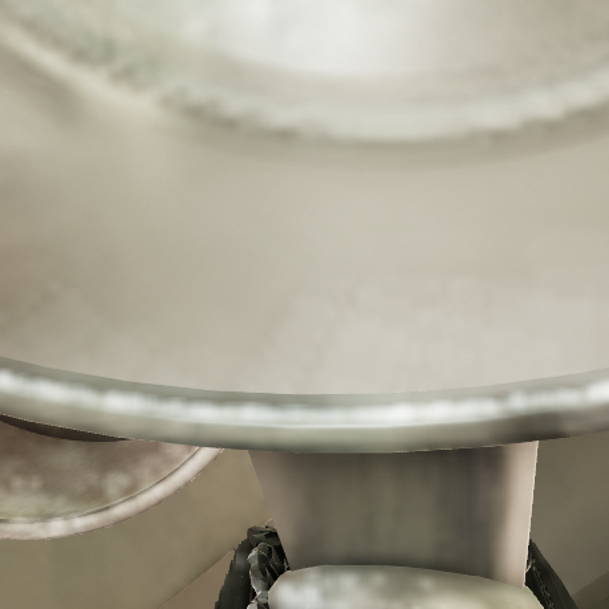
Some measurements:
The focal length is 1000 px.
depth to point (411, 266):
0.090 m.
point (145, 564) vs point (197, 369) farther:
Point (145, 564).
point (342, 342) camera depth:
0.073 m.
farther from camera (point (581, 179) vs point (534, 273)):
Point (581, 179).
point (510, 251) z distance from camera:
0.089 m.
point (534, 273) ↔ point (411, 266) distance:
0.012 m.
